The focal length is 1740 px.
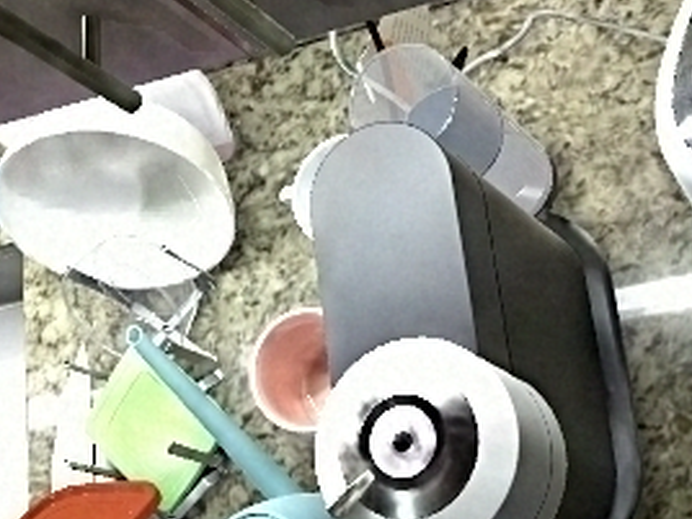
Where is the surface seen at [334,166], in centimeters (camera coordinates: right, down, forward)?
(-0.8, -6.4, 119.7)

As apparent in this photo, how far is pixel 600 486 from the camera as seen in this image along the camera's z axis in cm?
131.3

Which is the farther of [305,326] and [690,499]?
[305,326]

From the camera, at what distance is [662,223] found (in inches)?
55.11

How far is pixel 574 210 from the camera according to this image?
143.4cm

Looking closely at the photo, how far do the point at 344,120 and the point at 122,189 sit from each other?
217 millimetres

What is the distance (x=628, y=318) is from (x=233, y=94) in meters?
0.436

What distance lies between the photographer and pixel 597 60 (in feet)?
4.786

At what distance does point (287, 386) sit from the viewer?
146.4 centimetres

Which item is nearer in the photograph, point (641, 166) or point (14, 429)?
point (641, 166)

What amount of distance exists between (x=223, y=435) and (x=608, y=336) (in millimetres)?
311

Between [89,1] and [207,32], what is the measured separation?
0.228ft

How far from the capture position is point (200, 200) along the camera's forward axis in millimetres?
1566

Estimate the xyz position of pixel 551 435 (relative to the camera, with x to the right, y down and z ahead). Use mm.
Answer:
(132, 114, 1155)

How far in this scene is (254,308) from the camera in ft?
5.046

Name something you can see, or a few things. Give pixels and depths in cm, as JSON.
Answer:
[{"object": "metal rack", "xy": [202, 486], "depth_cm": 150.2}]

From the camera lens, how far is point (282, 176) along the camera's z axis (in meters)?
1.560
